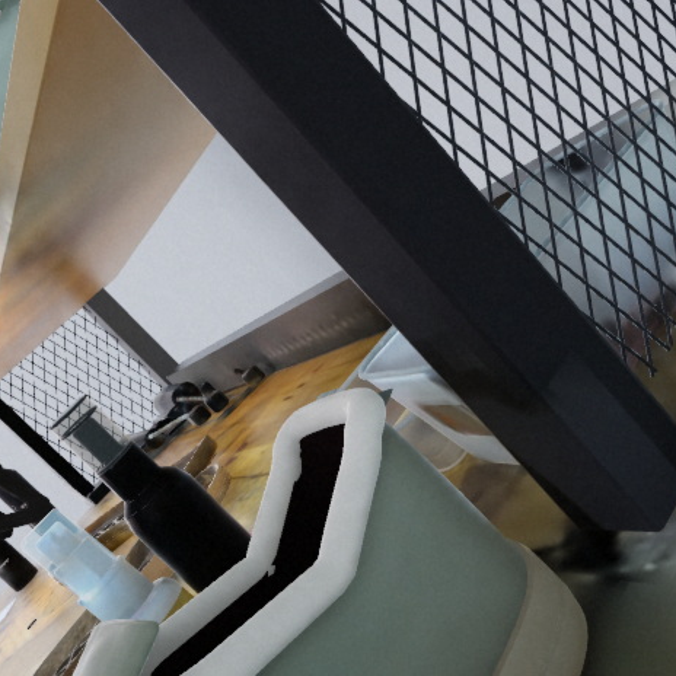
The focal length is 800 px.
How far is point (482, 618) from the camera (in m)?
0.225
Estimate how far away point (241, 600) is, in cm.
24.6
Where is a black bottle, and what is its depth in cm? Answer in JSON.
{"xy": [15, 564], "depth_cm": 107.8}
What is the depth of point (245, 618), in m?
0.247
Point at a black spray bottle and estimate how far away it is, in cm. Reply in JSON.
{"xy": [177, 516], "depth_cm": 36.6}
